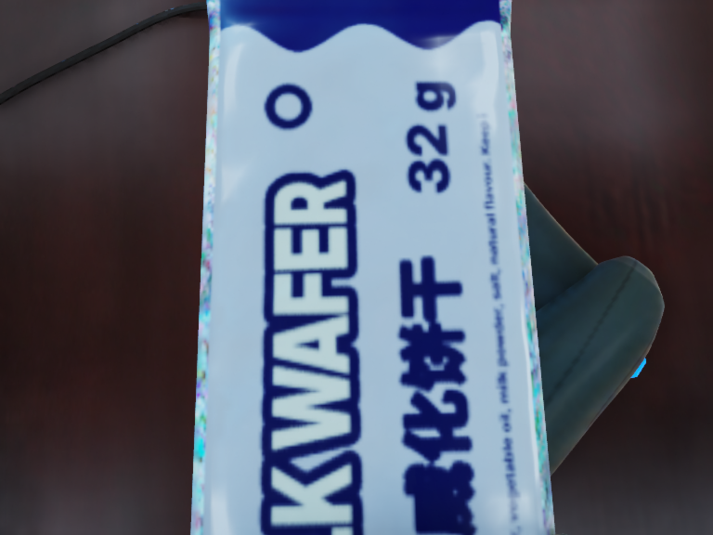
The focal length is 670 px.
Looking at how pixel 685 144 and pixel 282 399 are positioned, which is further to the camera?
pixel 685 144

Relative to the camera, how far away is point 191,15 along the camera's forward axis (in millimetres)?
303

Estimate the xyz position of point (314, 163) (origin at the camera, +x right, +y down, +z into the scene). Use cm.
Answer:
(-0.7, -1.8, 11.6)

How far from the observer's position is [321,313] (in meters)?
0.110

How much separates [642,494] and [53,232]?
254 millimetres

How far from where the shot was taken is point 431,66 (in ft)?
0.398

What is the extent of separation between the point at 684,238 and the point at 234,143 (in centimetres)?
22.4

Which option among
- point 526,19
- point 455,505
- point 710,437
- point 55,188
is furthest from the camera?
point 526,19

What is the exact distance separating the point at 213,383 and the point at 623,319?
0.143 metres

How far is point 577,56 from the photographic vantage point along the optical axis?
0.980 feet

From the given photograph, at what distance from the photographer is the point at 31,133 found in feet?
0.947

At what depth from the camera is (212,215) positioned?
0.115m

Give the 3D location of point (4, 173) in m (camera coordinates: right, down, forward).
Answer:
(-0.149, -0.040, 0.284)

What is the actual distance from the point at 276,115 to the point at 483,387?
0.058m

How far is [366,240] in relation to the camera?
0.113m

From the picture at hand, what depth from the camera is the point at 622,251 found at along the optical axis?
276 mm

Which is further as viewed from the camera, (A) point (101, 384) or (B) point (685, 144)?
(B) point (685, 144)

